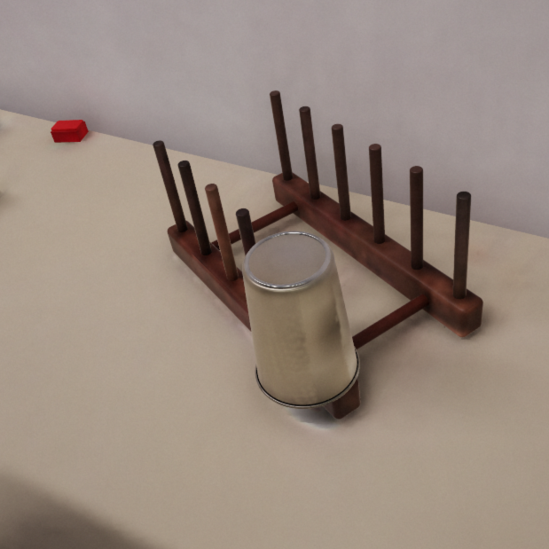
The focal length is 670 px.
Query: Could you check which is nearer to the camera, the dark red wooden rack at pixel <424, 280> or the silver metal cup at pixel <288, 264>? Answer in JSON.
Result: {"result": "silver metal cup"}
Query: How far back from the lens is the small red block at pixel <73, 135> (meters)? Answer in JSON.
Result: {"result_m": 0.70}
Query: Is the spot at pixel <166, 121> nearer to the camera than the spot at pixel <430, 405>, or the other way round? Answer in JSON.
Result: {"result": "spot at pixel <430, 405>"}
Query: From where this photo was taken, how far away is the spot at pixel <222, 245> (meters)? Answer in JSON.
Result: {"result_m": 0.44}
